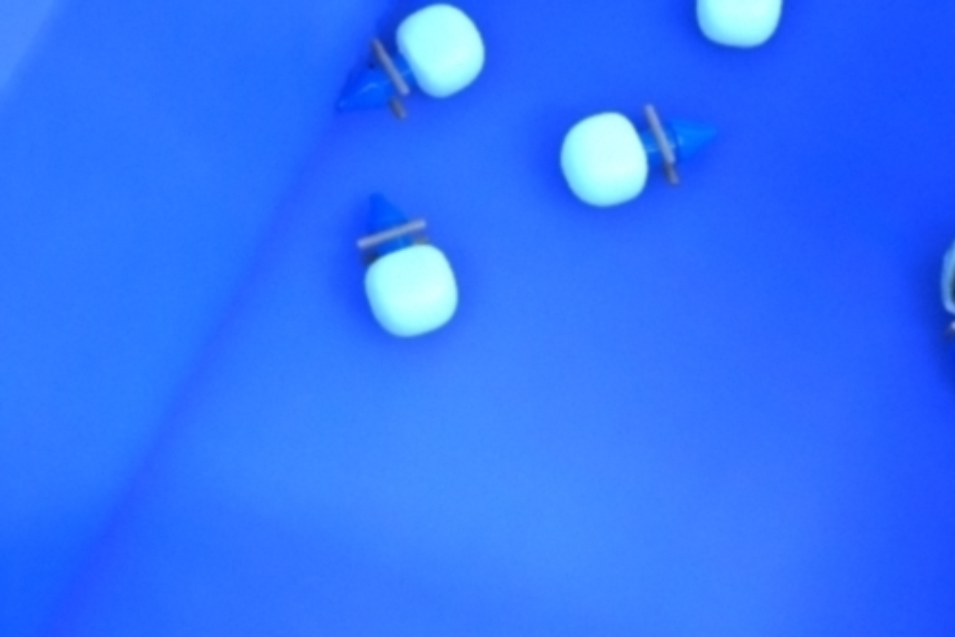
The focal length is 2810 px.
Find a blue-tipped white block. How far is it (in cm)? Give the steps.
Pixel: (423, 280)
Edge pixels: (365, 274), (437, 250)
Span in the image = √((437 - 365)² + (274 - 250)²) = 76 px
True span ≈ 1.1 cm
Distance from the camera = focal length × true span / span in the image = 2810 × 1.1 / 76 = 40.7 cm
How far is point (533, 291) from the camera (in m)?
0.411
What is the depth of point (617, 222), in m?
0.415
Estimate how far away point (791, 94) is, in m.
0.424
